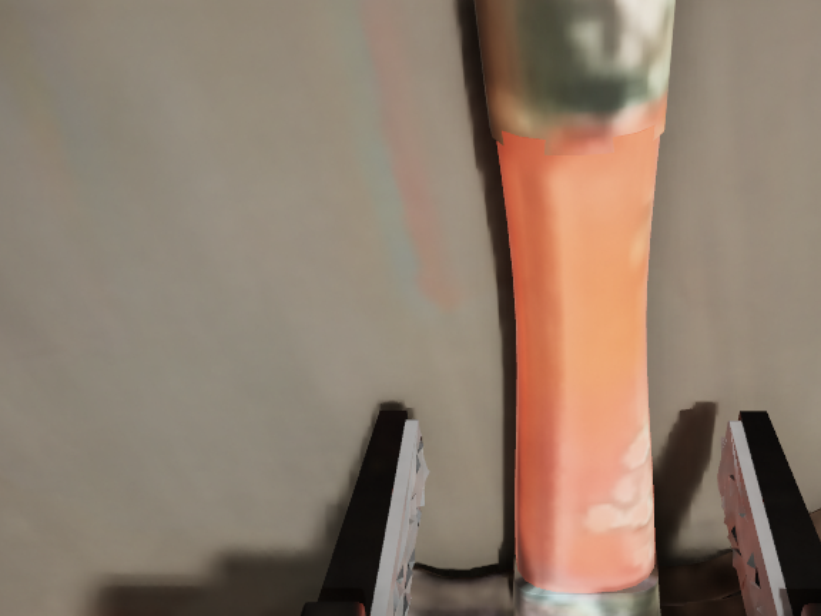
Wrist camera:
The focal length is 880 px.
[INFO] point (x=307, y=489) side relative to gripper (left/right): left
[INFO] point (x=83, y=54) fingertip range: 4 inches
